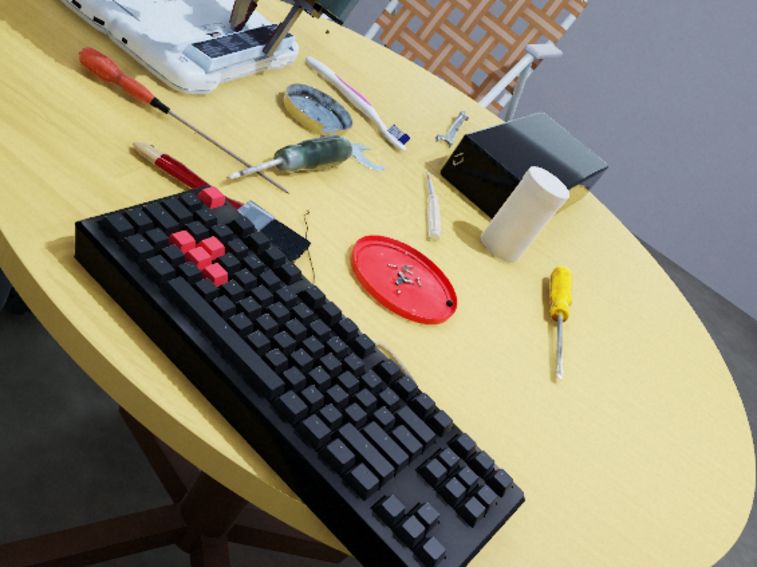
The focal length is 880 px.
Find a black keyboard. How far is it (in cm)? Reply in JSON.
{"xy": [416, 484], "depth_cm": 62.0}
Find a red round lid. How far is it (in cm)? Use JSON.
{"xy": [433, 303], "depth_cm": 87.6}
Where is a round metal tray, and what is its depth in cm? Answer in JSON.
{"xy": [299, 99], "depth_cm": 106.5}
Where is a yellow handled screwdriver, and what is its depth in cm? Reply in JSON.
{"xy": [558, 298], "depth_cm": 99.2}
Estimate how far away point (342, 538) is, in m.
0.588
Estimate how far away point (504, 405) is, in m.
0.814
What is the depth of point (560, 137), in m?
1.283
